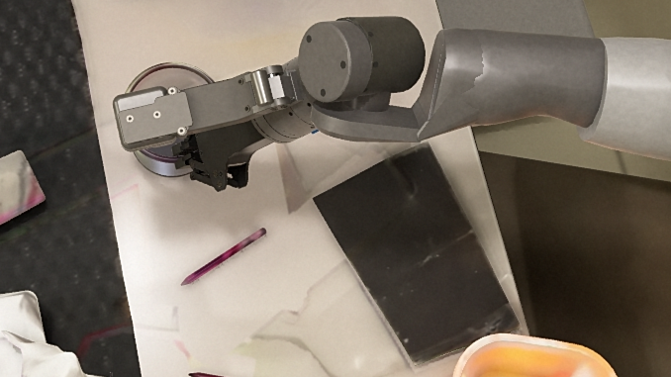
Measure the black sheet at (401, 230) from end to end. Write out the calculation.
True span ≈ 19.1 cm
Edges: (369, 167), (462, 348)
Span in the image = √((462 − 369)² + (348 − 167)²) = 203 px
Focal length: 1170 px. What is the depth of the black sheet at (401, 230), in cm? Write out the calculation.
Depth = focal length × true span ÷ span in the image = 1170 × 19.1 ÷ 203 = 110.1 cm
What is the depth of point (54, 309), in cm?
106.9
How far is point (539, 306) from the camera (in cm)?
146.0
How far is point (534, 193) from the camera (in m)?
1.507
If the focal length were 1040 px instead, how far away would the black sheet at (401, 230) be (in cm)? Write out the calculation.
Depth = focal length × true span ÷ span in the image = 1040 × 19.1 ÷ 203 = 97.9 cm
